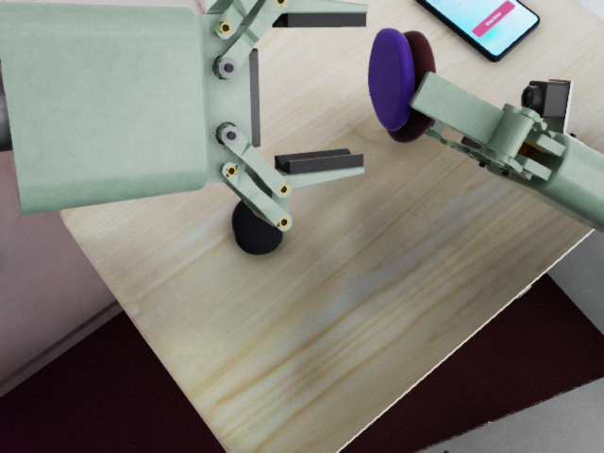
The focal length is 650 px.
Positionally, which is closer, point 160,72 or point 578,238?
point 160,72

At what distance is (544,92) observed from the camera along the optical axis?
0.435m

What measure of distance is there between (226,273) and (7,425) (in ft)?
3.028

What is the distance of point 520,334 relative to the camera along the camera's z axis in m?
1.288

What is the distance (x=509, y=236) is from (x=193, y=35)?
436 mm

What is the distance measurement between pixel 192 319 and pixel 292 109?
0.255 m

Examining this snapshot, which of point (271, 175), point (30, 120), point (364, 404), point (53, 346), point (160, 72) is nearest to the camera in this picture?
point (30, 120)

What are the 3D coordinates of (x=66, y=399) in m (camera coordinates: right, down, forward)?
(-0.485, 0.356, 1.346)

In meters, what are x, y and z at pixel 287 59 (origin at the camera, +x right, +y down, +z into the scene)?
(-0.017, -0.191, 0.750)

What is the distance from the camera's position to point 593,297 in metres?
1.204

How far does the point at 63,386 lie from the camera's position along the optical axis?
4.447ft

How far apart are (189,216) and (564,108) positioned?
402 millimetres

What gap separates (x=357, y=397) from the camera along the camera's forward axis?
2.036 feet

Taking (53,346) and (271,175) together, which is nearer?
(271,175)

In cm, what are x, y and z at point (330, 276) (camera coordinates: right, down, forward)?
(2.9, 5.0, 66.2)

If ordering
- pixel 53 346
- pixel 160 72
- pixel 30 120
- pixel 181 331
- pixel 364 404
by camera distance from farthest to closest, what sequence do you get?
pixel 53 346 > pixel 181 331 > pixel 364 404 > pixel 160 72 > pixel 30 120

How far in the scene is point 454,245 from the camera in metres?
0.658

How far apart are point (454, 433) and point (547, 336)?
265 millimetres

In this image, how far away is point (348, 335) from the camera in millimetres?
641

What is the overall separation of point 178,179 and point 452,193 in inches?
15.86

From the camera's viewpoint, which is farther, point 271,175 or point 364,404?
point 364,404

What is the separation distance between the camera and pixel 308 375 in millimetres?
633

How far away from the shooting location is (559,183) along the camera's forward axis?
0.414 meters
